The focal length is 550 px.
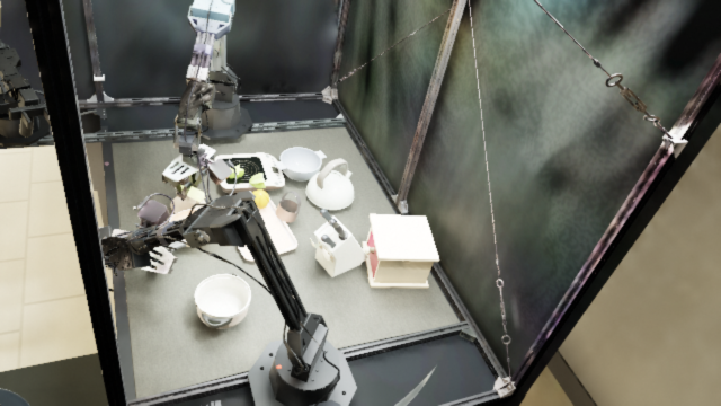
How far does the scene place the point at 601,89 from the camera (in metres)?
0.886

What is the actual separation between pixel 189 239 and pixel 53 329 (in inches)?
55.16

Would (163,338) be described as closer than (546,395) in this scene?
Yes

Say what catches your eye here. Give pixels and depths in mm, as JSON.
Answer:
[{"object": "white toy kettle", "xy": [332, 184], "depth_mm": 1511}, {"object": "steel biscuit cutter", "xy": [292, 204], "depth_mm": 1486}]

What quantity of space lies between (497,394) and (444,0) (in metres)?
0.884

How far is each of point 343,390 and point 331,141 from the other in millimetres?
894

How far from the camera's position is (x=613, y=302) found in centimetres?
187.3

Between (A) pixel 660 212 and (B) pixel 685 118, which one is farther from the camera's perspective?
(A) pixel 660 212

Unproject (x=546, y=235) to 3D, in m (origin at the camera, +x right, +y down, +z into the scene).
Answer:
(0.353, 0.061, 1.041)

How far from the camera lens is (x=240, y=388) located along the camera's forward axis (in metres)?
1.094

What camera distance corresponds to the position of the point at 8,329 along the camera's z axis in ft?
6.273

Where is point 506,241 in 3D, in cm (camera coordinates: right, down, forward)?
(30.7, 8.2, 115.7)

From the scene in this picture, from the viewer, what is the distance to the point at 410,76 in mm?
1453

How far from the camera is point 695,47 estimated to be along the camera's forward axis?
0.734 metres

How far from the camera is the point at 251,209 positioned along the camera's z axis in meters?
0.879

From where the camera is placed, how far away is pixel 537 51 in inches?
39.66

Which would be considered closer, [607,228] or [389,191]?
[607,228]

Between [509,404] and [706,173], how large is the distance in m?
0.871
